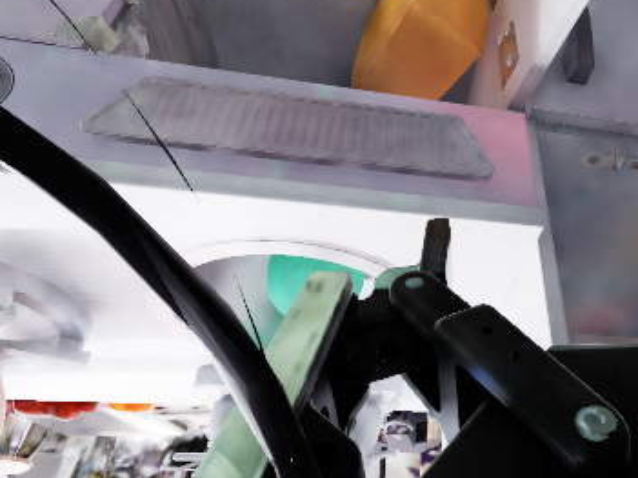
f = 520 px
the surface at column 506, row 13 depth (from camera):
32.8 cm.
the surface at column 555, row 449 to the surface at column 506, row 13 straight line:
33.1 cm.
sensor-to-surface at column 504, row 237 distance:
24.5 cm.
line length the surface at column 444, row 117 to the orange yellow toy at pixel column 418, row 17:
9.3 cm.
proximity winner the orange yellow toy at pixel column 418, row 17 vs the surface at column 211, row 42:
The orange yellow toy at pixel column 418, row 17.
greater camera distance (the surface at column 555, row 449, the surface at column 444, row 117):
The surface at column 444, row 117.
larger camera distance the surface at column 626, row 79 or the surface at column 564, row 348:
The surface at column 626, row 79.
